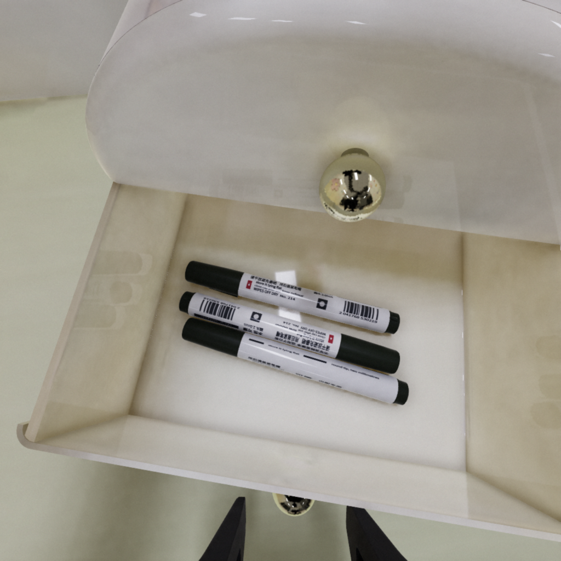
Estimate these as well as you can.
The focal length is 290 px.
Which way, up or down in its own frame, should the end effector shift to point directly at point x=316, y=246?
Up

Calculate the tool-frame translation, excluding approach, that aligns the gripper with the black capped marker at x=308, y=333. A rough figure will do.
1 cm right; 5 cm up

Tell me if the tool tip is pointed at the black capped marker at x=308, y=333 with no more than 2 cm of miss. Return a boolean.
False

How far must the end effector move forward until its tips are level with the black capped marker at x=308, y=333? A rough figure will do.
Around 7 cm

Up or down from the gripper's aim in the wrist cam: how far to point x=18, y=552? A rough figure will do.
14 cm down

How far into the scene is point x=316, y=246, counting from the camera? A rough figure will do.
Around 20 cm

